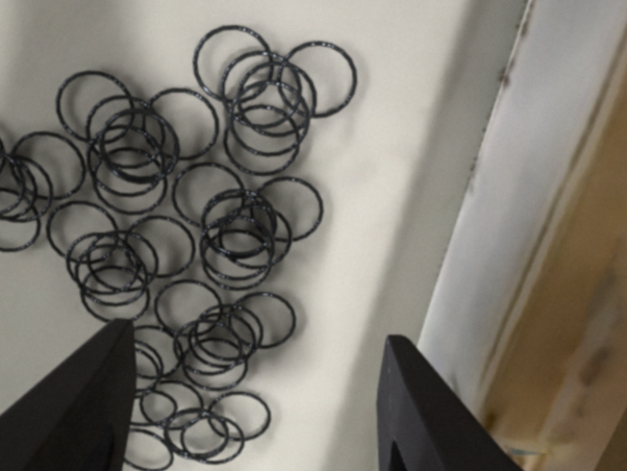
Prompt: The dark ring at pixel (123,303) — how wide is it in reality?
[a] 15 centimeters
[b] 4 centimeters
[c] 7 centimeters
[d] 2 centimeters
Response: [d] 2 centimeters

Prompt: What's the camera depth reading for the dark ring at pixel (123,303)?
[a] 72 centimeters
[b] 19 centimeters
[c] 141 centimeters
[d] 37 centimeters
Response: [b] 19 centimeters

